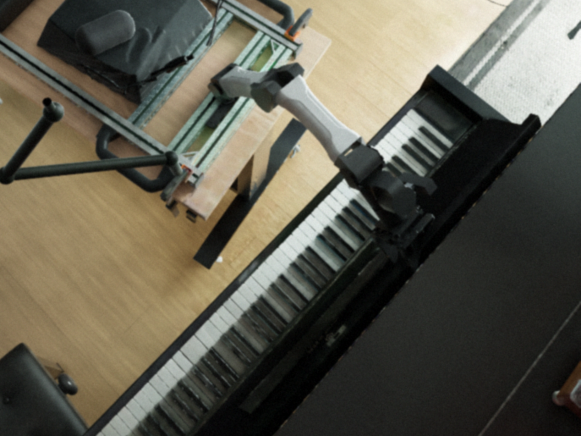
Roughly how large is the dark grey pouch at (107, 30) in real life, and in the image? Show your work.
True span ≈ 14.4 cm
Opposite edges: (77, 45), (132, 20)
Span in pixels = √((132 − 77)² + (45 − 20)²) = 60 px
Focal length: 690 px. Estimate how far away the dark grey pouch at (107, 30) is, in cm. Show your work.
Depth = focal length × true span ÷ span in pixels = 690 × 14.4 ÷ 60 = 165.6 cm
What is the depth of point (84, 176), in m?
2.547
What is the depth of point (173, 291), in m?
2.378
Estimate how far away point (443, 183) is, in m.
1.634
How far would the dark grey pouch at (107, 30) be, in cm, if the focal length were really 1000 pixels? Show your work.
Depth = focal length × true span ÷ span in pixels = 1000 × 14.4 ÷ 60 = 240.0 cm
